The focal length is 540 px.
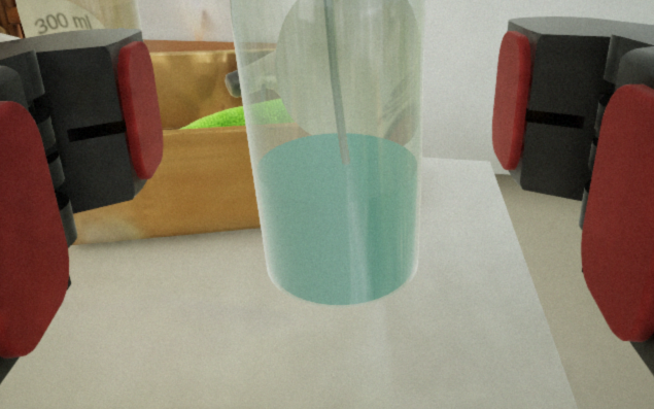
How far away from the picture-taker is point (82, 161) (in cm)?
12.8

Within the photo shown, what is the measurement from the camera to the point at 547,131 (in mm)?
129

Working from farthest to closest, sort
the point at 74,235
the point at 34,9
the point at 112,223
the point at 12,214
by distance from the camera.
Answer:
the point at 112,223 > the point at 34,9 > the point at 74,235 > the point at 12,214

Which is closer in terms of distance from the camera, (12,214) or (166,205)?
(12,214)

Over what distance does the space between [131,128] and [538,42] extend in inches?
3.86

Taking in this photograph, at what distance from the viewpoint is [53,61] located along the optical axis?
118 millimetres

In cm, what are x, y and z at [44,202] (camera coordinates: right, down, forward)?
(-4.5, 0.0, 8.7)

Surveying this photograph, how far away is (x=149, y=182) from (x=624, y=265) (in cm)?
27.5

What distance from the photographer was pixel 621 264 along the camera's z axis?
0.077 meters

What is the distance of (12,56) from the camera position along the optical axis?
0.098m

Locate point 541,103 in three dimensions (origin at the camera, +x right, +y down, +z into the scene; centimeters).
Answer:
(5.0, -2.4, 12.7)

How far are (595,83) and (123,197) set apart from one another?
4.50 inches

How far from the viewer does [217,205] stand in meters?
0.327

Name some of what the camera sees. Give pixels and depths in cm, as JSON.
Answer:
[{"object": "spray bottle", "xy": [317, 157], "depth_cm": 16.4}]

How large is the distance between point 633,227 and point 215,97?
0.403 meters

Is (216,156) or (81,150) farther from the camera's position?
(216,156)

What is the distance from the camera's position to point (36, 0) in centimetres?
28.0

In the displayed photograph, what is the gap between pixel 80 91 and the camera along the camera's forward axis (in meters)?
0.123
